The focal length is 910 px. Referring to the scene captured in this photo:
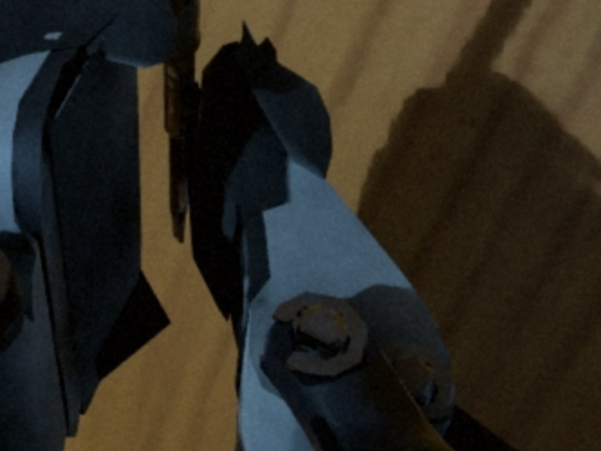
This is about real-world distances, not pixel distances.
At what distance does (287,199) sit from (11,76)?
1.40 inches

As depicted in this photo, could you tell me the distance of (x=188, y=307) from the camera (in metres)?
0.220

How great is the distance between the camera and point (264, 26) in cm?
18.9

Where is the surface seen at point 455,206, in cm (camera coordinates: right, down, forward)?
(3.4, -0.5, 21.1)

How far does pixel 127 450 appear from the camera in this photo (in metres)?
0.238

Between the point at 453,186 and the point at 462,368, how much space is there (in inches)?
1.91

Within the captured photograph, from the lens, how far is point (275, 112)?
0.106 m

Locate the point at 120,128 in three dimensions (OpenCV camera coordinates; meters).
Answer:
(-0.020, -0.011, 0.101)

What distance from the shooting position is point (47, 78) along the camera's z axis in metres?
0.084

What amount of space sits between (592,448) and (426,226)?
7.6cm

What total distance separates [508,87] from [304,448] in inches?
4.94

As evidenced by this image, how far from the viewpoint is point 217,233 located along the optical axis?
10.8 centimetres

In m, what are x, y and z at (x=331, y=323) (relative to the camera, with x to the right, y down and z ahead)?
(0.003, 0.009, 0.085)

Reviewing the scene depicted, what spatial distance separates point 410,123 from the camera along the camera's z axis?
0.201 meters

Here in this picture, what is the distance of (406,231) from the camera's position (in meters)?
0.213

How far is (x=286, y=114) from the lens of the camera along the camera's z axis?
0.106 m
